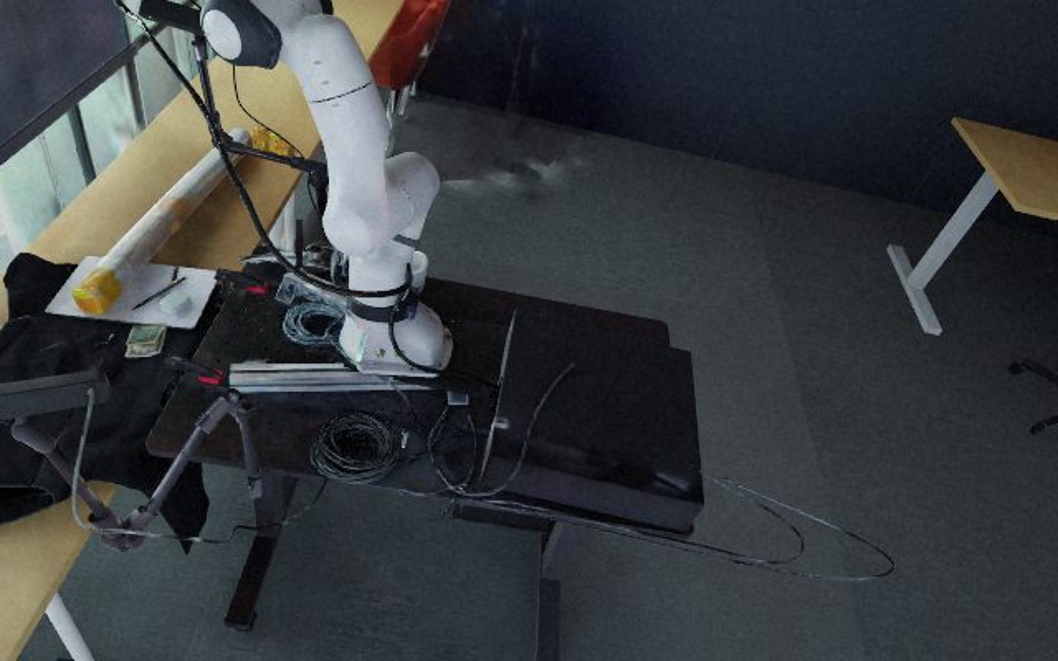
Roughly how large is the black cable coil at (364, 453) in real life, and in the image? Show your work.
True span ≈ 14.9 cm
Endpoints: (320, 431), (393, 467)
Apparent span = sqrt((393 - 320)^2 + (467 - 431)^2) = 81 px
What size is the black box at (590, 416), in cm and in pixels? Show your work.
True span ≈ 40.1 cm
Endpoints: (496, 395), (699, 442)
Apparent span = sqrt((699 - 496)^2 + (442 - 395)^2) = 208 px
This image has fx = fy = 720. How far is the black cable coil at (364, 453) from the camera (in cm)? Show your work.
Depth = focal length * true span / apparent span = 720 * 14.9 / 81 = 132.4 cm
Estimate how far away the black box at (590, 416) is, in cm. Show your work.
Depth = focal length * true span / apparent span = 720 * 40.1 / 208 = 138.8 cm
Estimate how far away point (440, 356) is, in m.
1.45
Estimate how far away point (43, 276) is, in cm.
154.7
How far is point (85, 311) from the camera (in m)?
1.51
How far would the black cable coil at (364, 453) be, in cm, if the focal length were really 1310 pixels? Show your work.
Depth = focal length * true span / apparent span = 1310 * 14.9 / 81 = 241.0 cm
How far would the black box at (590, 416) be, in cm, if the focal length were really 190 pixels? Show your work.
Depth = focal length * true span / apparent span = 190 * 40.1 / 208 = 36.6 cm
